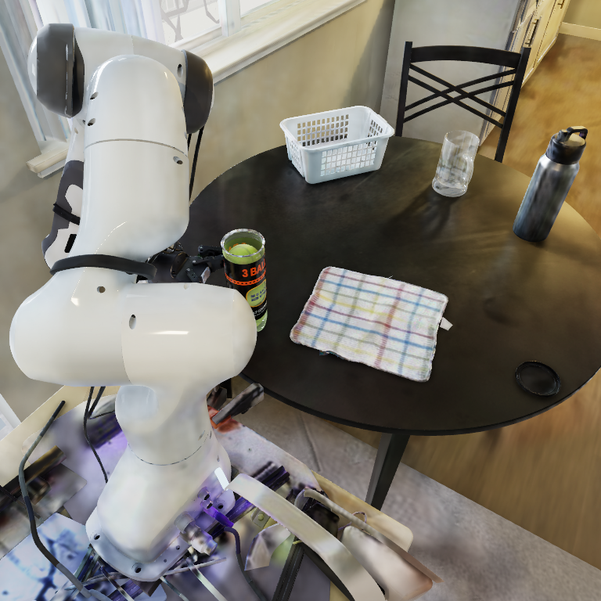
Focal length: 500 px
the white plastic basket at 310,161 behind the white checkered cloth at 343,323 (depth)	31.0 cm.
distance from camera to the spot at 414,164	149.4 cm.
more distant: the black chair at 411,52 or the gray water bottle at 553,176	The black chair.
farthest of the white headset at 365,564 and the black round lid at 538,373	The black round lid.
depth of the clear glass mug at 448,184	135.7 cm.
